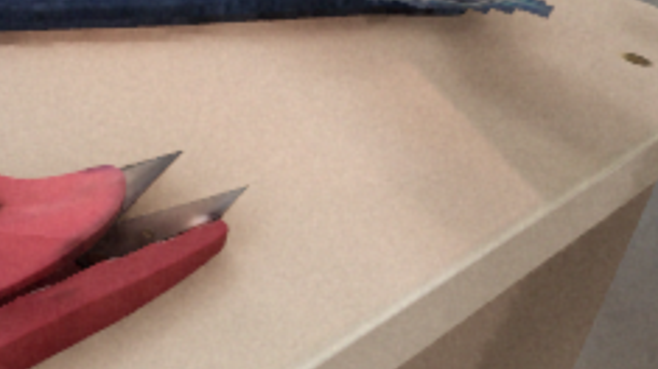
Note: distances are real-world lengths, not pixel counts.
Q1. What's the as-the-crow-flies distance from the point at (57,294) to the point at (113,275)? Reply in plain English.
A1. approx 1.1 centimetres

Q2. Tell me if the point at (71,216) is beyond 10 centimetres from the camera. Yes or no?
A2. Yes

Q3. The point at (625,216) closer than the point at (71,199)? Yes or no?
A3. No

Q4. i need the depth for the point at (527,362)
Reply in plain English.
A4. I'd estimate 34.6 centimetres.

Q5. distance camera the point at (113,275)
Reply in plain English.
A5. It's roughly 16.2 centimetres from the lens.

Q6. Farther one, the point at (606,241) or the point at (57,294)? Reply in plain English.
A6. The point at (606,241), by depth.

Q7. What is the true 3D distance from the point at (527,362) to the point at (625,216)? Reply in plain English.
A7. That's roughly 5.8 centimetres.

